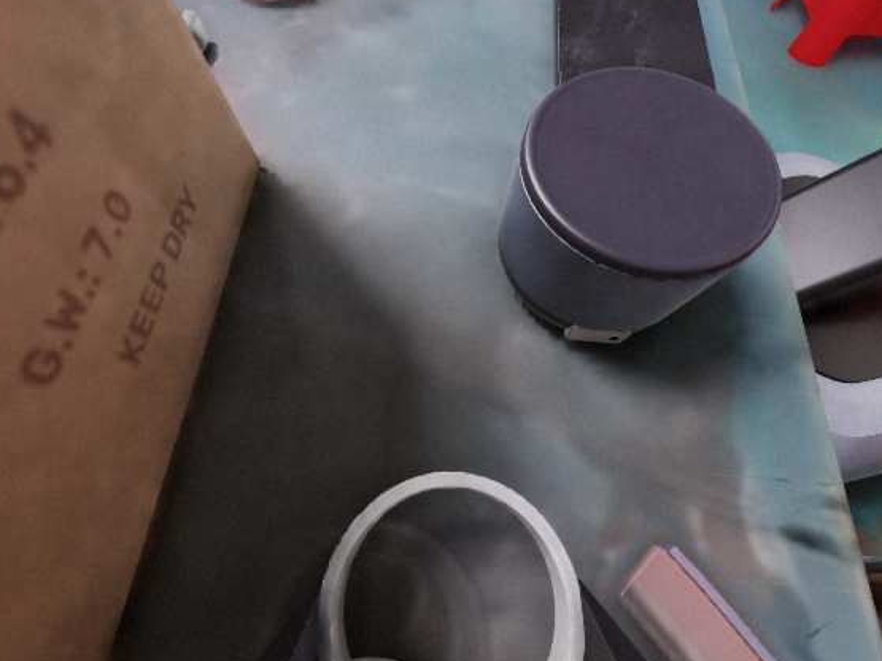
To aim straight at the pink box cutter, how far up or down in the tool frame should the gripper travel (millimeters)? Answer: The tool-frame vertical offset from the gripper line to the pink box cutter comes out to 29 mm down.
How much approach distance remains between the fingertips and the pink box cutter (millimeters)? Answer: The pink box cutter lies ahead of the gripper tips, along the gripper axis, by 11 mm.
Does the end effector need a leftward or rightward shift to align with the pink box cutter? Answer: Measured against the claw, the pink box cutter lies right.
